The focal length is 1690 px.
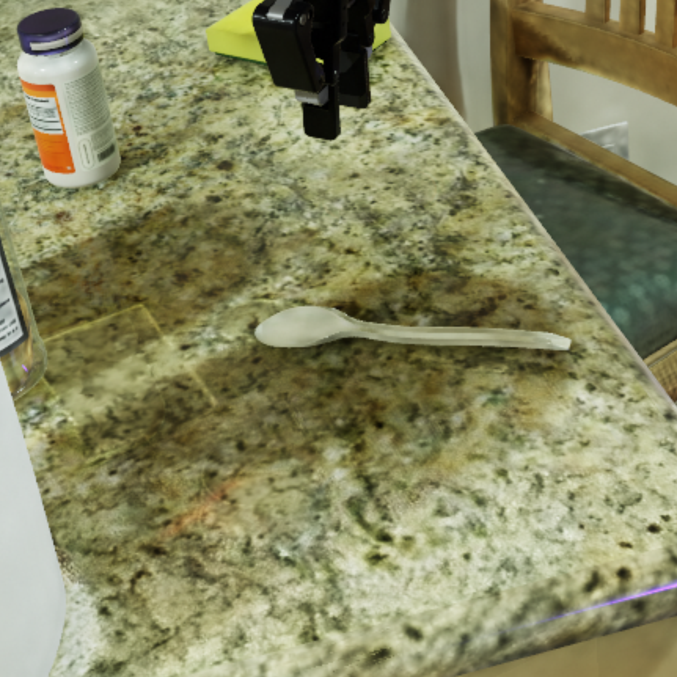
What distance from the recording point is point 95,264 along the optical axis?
999 mm

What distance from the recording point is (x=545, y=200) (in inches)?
63.81

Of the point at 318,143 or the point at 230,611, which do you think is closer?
the point at 230,611

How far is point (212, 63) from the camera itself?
3.957 ft

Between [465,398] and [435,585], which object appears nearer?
[435,585]

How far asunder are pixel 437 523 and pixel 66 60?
42.0 centimetres

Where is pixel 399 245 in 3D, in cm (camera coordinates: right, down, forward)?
(3.5, -5.3, 97.2)

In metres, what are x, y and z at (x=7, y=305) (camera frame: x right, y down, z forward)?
(-0.169, -0.017, 0.861)

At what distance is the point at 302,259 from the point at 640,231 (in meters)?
0.670

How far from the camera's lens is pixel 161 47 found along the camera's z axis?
1240 mm

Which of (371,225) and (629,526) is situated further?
(371,225)

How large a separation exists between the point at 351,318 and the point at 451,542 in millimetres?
182

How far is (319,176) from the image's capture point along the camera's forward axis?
3.448 ft

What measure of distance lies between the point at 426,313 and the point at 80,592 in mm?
257

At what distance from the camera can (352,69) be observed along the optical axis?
40.10 inches

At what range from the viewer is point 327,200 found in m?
1.026

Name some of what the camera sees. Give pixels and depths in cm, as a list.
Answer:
- white spoon [322, 321]: 89.7 cm
- pill bottle [90, 159]: 106.6 cm
- wooden chair [636, 248]: 154.9 cm

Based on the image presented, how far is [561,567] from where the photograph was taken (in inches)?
29.04
